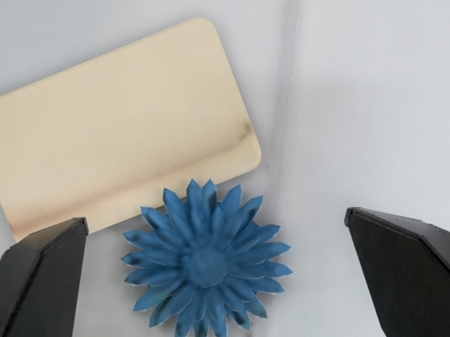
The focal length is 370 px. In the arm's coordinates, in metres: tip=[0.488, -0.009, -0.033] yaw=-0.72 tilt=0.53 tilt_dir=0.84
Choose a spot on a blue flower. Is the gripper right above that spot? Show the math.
Blue flower: pixel (221, 244)
Where the gripper would land: (210, 214)
Error right in the image ≈ 0.004 m
Error up in the image ≈ -0.010 m
Image right, in the arm's axes = (cos(yaw), sin(yaw)) = (cos(-0.72), sin(-0.72)) = (0.752, -0.659)
Image up, in the arm's axes = (-sin(yaw), cos(yaw)) = (0.659, 0.752)
Move = error right * image right + error up * image up = 0.004 * (0.752, -0.659) + (-0.010) * (0.659, 0.752) = (-0.004, -0.010) m
Target = tip + move = (0.488, -0.009) + (-0.004, -0.010) = (0.484, -0.019) m
Length of the move = sqrt((-0.004)^2 + (-0.010)^2) = 0.011 m
Lined up (within 0.02 m)? 0.011 < 0.02, so yes
